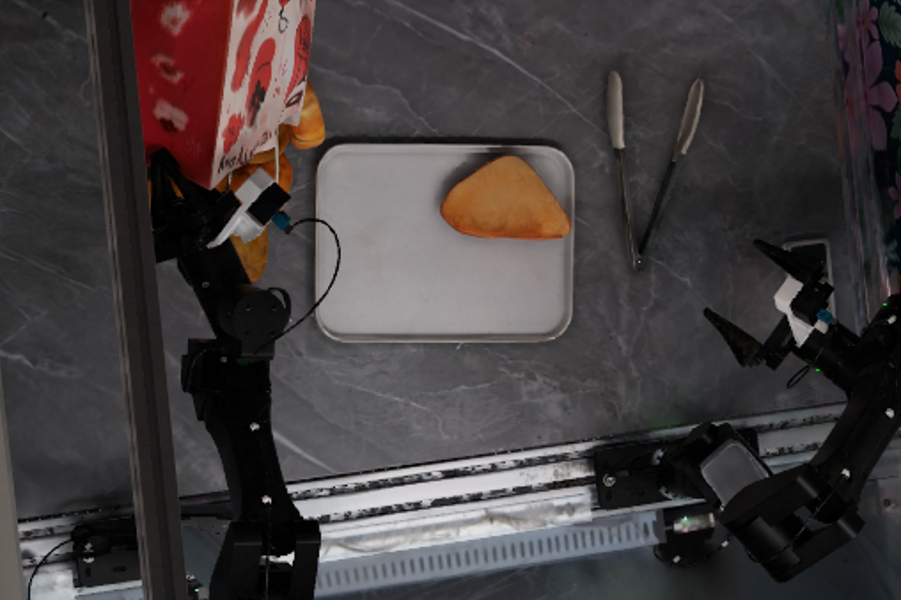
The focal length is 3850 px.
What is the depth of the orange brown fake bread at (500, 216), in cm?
434.2
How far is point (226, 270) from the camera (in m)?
3.923
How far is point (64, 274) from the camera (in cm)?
418.3
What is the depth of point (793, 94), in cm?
444.0
